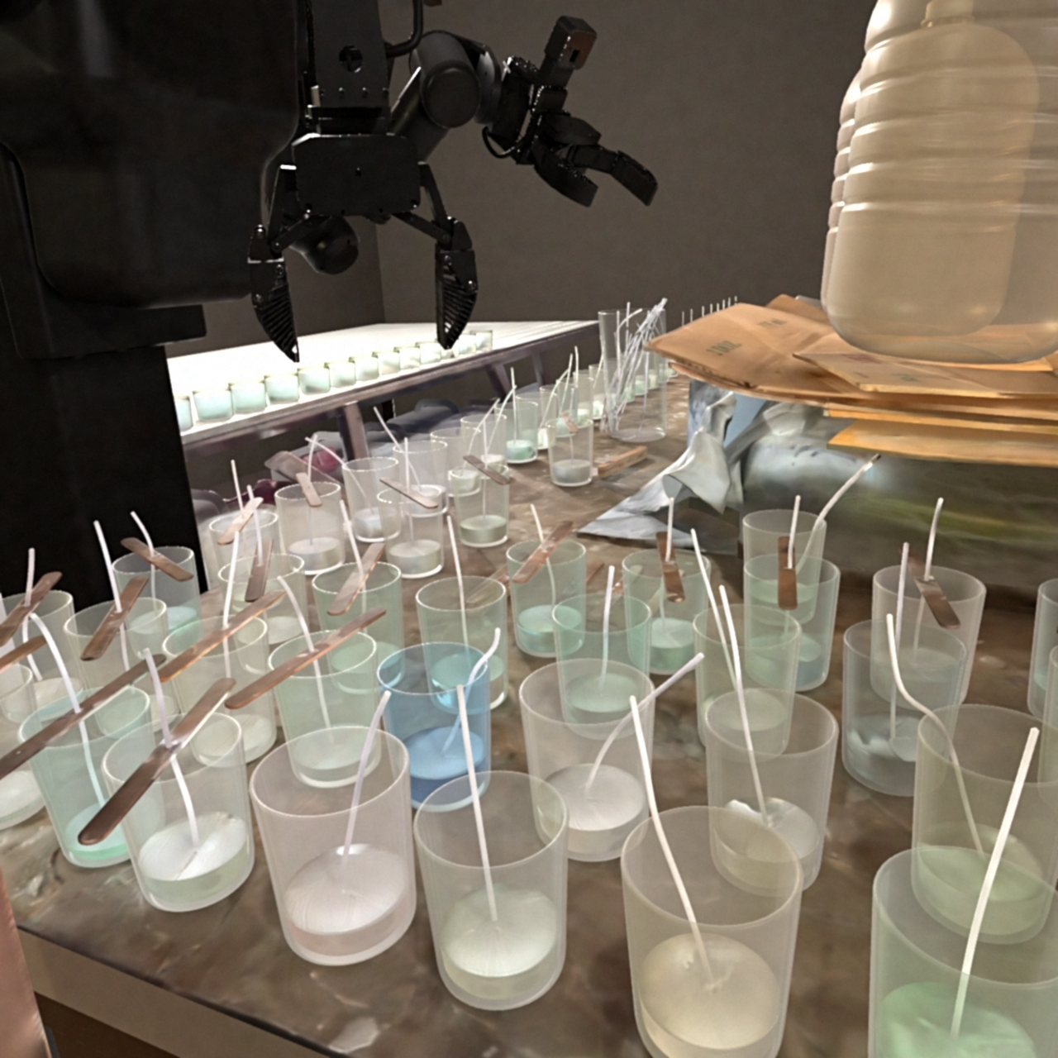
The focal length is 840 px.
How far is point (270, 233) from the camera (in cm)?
56.1
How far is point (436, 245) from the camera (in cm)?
60.8
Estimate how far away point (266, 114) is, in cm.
74.1
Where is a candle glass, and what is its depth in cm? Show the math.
Pixel: (346, 835)
Edge pixels: (318, 730), (373, 956)
Apparent span = √((373 - 318)² + (956 - 730)²) = 233 px
Physical span ≈ 9.1 cm
Distance from the camera = focal length · physical span / apparent span = 840 · 9.1 / 233 = 32.8 cm
